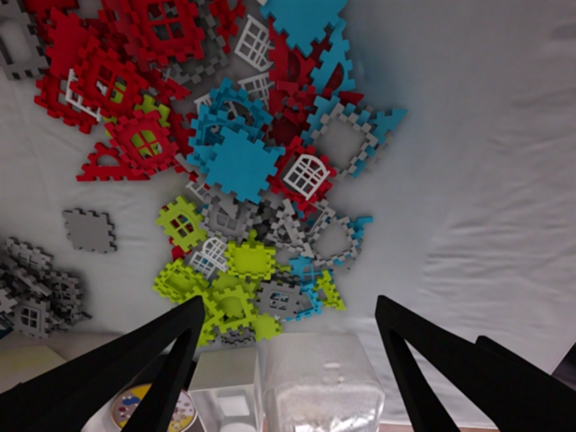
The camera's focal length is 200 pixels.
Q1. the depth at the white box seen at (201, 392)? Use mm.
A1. 293 mm.

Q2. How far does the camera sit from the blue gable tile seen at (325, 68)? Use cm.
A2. 17 cm.

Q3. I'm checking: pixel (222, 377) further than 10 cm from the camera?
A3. Yes.

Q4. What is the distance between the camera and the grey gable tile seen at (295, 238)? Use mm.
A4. 212 mm.

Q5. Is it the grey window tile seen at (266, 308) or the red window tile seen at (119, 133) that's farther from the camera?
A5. The grey window tile.

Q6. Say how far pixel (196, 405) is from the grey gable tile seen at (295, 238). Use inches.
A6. 11 in.

